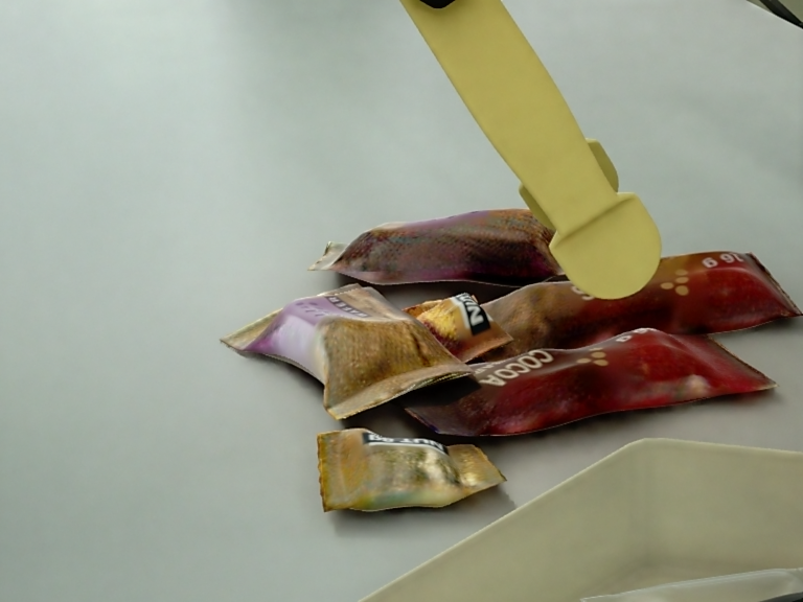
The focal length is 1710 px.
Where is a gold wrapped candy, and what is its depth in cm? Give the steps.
Position in the image: (391, 469)
Edge pixels: (319, 470), (495, 467)
Apparent size = sqrt((495 - 319)^2 + (470 - 467)^2) = 176 px
Physical size: about 4.2 cm
Depth = focal length * physical size / apparent size = 1710 * 4.2 / 176 = 40.8 cm
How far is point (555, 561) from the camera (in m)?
0.349
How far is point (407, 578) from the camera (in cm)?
31.9
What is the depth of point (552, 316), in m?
0.470
